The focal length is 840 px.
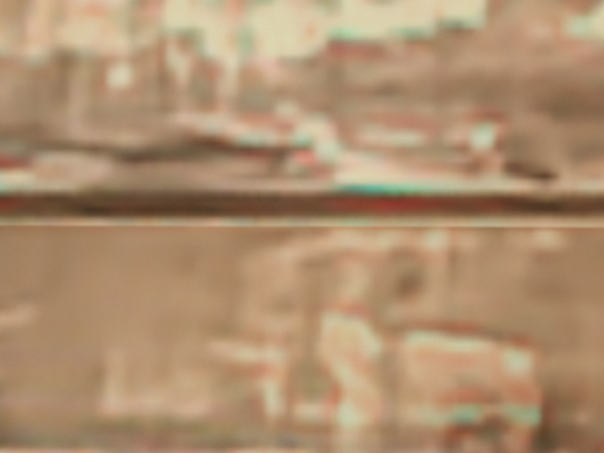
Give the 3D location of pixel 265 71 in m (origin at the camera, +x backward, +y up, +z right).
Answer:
(-0.146, 0.027, -0.006)

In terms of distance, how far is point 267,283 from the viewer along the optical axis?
0.490 ft

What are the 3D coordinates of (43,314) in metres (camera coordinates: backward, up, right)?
(-0.153, -0.016, -0.046)

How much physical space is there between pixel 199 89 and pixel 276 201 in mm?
23

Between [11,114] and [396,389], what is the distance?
8.2 centimetres

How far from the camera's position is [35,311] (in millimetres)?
153

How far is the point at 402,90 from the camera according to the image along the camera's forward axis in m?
0.144

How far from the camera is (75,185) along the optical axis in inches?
5.89

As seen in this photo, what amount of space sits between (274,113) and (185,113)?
1.5 cm

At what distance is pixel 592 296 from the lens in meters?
0.145

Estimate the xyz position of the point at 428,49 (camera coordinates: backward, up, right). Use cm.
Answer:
(-14.3, 3.0, 2.2)

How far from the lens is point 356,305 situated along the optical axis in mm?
148

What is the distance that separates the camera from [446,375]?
0.148 meters

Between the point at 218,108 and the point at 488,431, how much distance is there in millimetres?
74

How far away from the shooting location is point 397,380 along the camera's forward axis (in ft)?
0.489

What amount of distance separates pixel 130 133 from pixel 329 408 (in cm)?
6.0

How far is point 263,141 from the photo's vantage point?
14.6 centimetres

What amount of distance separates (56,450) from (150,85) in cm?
6.8
